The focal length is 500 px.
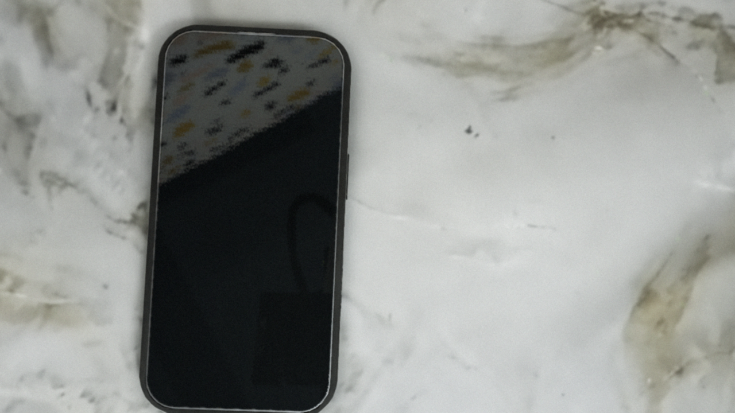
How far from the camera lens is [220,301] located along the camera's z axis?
0.19m

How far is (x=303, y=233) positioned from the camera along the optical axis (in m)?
0.20

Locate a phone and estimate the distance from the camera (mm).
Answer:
(271, 298), 194 mm

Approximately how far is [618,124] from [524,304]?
0.09m

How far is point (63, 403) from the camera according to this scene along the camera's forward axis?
19.8 cm

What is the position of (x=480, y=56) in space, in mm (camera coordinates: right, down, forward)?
(47, -63, 212)

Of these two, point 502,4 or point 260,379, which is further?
point 502,4

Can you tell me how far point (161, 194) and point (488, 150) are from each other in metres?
0.13

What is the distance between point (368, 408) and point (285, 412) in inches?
1.32

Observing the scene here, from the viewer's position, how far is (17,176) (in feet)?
0.67

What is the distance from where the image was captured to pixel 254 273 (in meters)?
0.19

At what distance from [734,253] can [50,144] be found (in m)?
0.29

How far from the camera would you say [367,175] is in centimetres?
20.8

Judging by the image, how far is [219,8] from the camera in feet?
0.69

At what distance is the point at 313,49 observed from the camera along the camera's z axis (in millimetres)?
198

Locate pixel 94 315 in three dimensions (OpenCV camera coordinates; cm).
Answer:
(-10.9, 4.4, 20.1)

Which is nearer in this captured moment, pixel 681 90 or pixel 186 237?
pixel 186 237

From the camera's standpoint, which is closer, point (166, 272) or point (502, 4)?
point (166, 272)
